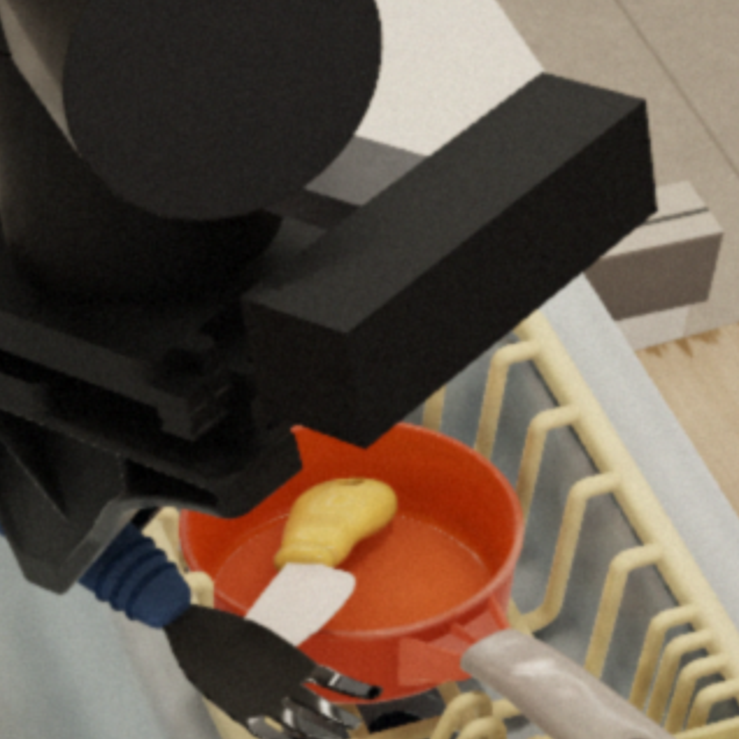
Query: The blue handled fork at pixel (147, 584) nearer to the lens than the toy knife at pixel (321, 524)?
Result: Yes
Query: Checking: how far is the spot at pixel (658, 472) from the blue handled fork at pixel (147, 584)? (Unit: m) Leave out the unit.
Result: 0.176
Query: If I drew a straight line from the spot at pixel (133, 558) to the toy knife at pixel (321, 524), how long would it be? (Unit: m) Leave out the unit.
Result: 0.124
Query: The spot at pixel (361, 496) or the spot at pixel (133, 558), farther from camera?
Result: spot at pixel (361, 496)
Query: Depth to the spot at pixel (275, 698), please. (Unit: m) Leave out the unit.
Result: 0.726
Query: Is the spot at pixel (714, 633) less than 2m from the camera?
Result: Yes
